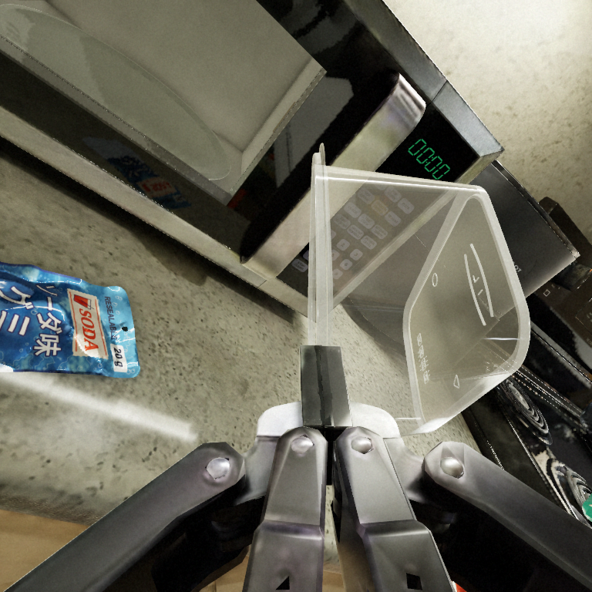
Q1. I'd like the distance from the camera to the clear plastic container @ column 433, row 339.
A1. 139 mm.

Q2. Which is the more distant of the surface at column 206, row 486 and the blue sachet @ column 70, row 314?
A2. The blue sachet @ column 70, row 314.

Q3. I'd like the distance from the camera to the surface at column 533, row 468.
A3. 527 mm.

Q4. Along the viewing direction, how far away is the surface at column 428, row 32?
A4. 601 mm.

